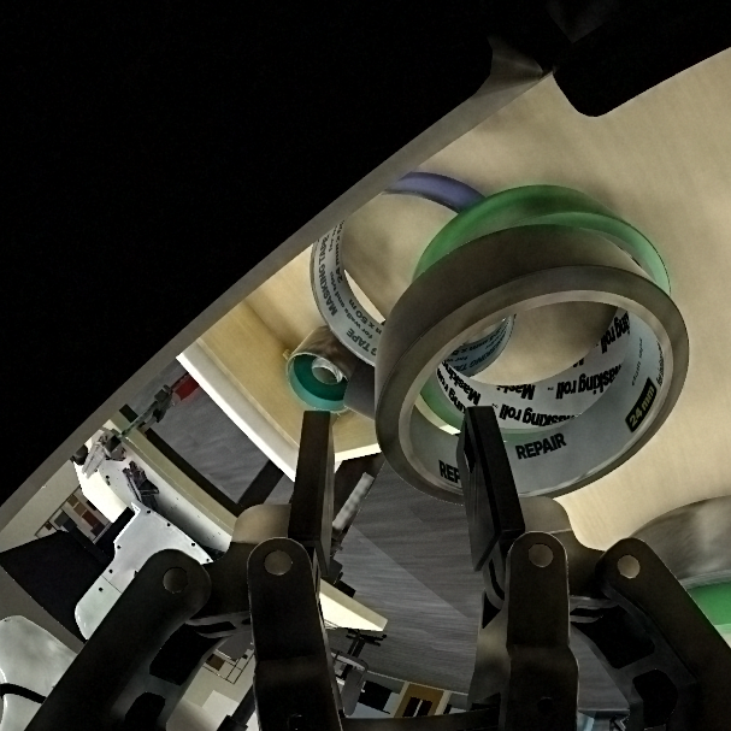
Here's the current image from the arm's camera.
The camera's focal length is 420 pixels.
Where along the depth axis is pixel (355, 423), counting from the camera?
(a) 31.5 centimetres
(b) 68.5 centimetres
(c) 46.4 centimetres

(c)

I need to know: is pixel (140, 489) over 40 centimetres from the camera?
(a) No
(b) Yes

(b)

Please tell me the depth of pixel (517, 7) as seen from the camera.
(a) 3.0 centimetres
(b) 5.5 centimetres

(b)

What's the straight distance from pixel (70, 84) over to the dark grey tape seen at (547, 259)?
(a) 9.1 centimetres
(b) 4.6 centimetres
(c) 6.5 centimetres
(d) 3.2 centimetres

(a)

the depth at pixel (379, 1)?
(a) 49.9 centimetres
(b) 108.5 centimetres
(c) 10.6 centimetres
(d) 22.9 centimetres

(c)

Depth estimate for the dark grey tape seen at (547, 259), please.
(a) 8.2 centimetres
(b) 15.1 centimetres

(a)

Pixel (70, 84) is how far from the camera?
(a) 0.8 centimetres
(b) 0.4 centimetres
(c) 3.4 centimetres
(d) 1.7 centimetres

(c)

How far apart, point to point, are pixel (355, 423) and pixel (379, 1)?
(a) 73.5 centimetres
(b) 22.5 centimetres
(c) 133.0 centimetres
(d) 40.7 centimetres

(d)

